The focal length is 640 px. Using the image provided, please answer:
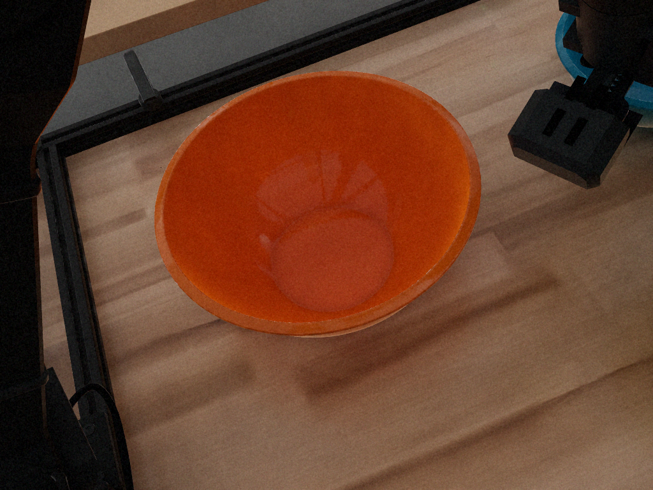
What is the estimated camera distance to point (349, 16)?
2049 mm

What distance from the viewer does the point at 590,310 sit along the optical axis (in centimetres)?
45.6

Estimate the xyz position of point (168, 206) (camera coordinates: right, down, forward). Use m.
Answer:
(-0.110, -0.027, 0.447)

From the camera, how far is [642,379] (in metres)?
0.424

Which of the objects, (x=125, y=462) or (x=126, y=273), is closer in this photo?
(x=125, y=462)

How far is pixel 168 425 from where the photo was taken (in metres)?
0.457

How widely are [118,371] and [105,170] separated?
210 mm

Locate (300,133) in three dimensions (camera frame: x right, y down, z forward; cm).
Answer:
(-2.1, -9.0, 52.0)

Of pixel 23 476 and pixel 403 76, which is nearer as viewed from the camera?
pixel 23 476

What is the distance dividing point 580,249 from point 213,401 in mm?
294

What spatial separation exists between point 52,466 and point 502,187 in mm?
390

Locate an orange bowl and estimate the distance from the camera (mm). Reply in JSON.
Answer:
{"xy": [326, 179], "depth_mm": 534}

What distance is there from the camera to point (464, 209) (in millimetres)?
416

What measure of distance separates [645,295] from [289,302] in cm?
25.7

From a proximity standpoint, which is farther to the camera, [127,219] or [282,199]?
[127,219]

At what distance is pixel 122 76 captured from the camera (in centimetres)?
205.6

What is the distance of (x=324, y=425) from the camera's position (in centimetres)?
44.0

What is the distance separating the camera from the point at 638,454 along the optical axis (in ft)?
1.311
